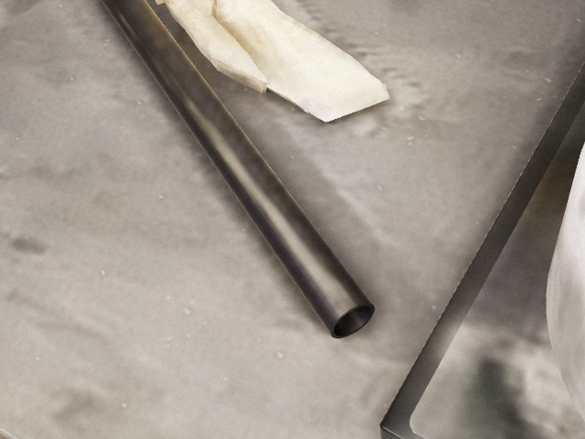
**whether the crumpled tan scrap at (269,34) is farther from the viewer than the dark tube at (302,248)
(1) Yes
(2) No**
(1)

**How much farther than the surface at (573,291) is the surface at (4,210) from the camera?
(1) 16.9 centimetres
(2) 34.1 centimetres
(3) 68.6 centimetres
(4) 138.2 centimetres**
(1)

**What's the distance from my viewpoint to the surface at (415,316)?
(1) 69.4 centimetres
(2) 15.7 centimetres
(3) 33.0 centimetres
(4) 146.0 centimetres**
(3)

**depth check: the surface at (373,17) vs the surface at (124,404), which is farther
(1) the surface at (124,404)
(2) the surface at (373,17)**
(2)

**What's the distance to the surface at (209,93) from the camera position?
(1) 76.4 centimetres
(2) 39.4 centimetres**
(2)

**What's the depth of the surface at (41,336) in this frame?
(1) 34.7 centimetres
(2) 62.9 centimetres**
(1)

